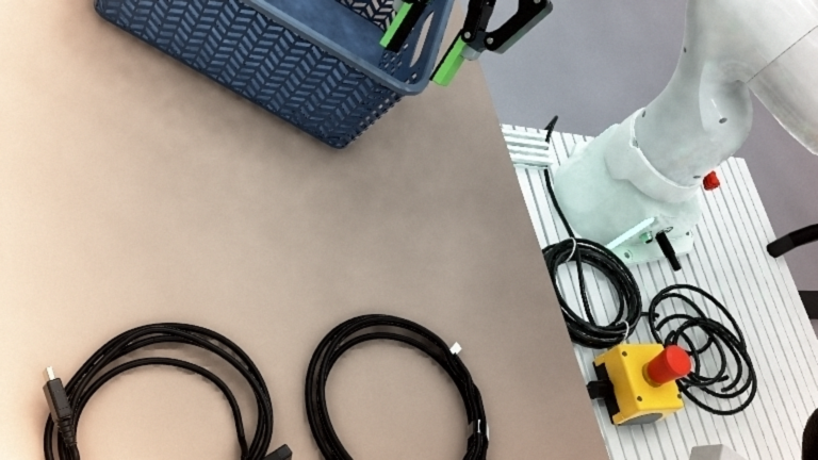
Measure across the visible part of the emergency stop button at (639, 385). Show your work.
Real size ≈ 9.3 cm
Edge pixels: (639, 344), (639, 424)
Size in the image = 424 - 344 = 80 px
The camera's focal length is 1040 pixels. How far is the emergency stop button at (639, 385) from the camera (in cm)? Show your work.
Depth = focal length * real size / size in the image = 1040 * 9.3 / 80 = 120.9 cm
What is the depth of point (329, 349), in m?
0.87
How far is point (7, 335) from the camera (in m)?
0.76
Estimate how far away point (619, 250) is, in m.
1.33
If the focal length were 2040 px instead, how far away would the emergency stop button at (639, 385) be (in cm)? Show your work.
Depth = focal length * real size / size in the image = 2040 * 9.3 / 80 = 237.2 cm
